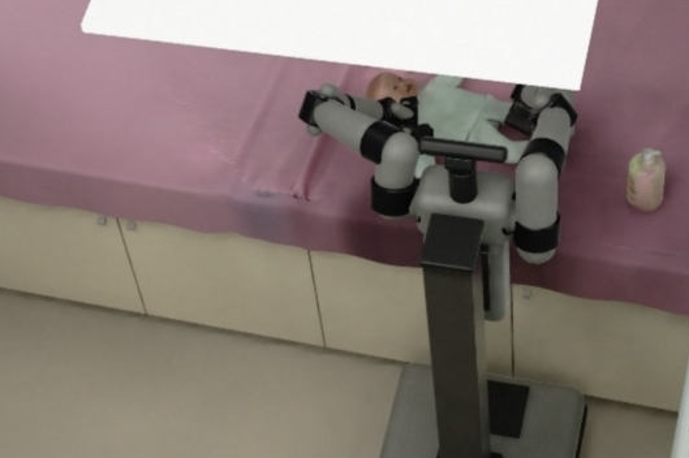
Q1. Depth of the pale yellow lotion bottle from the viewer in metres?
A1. 4.24 metres.

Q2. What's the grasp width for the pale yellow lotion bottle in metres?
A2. 0.08 metres.

